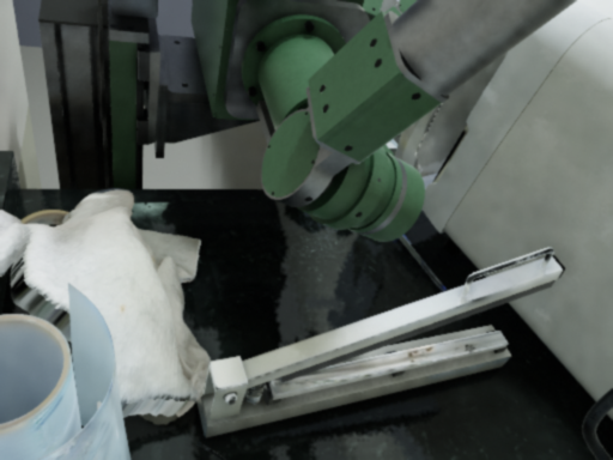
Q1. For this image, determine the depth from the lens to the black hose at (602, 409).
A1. 0.540 m

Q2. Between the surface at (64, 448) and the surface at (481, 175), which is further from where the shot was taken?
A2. the surface at (481, 175)

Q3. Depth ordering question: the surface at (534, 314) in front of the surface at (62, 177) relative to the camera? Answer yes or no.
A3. yes

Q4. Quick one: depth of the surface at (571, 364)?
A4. 0.650 m

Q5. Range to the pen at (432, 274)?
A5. 0.773 m

